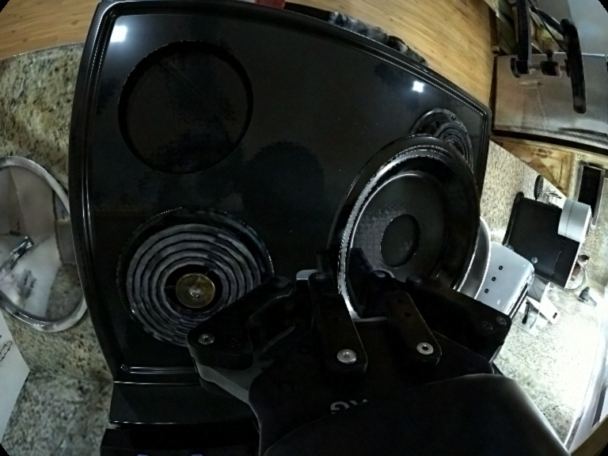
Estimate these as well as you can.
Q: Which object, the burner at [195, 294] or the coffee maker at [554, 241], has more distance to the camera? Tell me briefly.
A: The coffee maker is more distant.
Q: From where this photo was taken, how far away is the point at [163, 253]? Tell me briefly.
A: Approximately 28.1 cm.
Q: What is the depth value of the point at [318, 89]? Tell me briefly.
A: About 30.9 cm.
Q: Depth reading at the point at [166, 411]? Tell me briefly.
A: Approximately 28.5 cm.
